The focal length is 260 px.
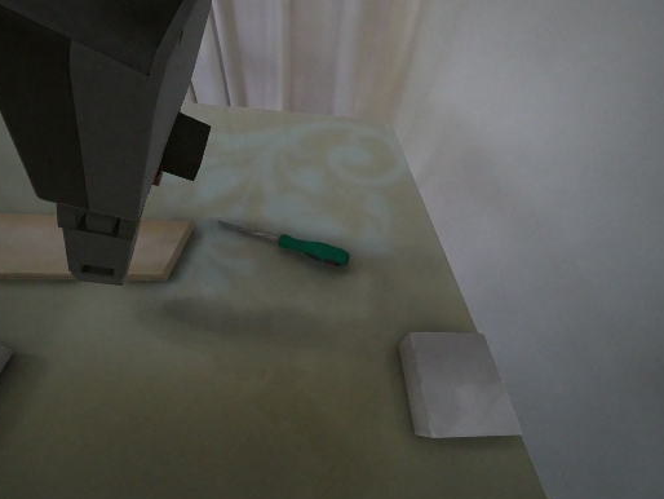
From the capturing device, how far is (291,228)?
389 mm

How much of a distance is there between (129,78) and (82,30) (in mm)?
13

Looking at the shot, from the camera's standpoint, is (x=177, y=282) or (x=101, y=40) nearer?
(x=101, y=40)

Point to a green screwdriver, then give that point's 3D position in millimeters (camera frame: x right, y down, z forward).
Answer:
(327,254), at (-7, 3, 339)

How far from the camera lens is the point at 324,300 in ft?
1.093

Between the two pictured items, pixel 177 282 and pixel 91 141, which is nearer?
pixel 91 141

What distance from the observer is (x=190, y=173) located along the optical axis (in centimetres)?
18.4

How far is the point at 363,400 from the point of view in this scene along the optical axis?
280 mm

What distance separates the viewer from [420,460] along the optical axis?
0.855 feet

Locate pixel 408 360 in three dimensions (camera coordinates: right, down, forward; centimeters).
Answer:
(8.1, 11.5, 28.4)

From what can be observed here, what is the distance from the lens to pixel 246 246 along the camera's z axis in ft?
1.181

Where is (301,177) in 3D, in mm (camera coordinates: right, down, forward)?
(-56, -134, 455)

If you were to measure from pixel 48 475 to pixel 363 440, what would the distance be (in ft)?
0.851

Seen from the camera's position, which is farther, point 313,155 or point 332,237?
point 313,155

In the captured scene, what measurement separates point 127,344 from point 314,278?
0.695ft

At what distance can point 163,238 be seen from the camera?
32.9 centimetres

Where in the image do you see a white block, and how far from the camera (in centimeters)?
[446,402], 25.0 centimeters

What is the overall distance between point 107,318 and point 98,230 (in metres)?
0.171

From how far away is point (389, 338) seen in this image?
31.9cm
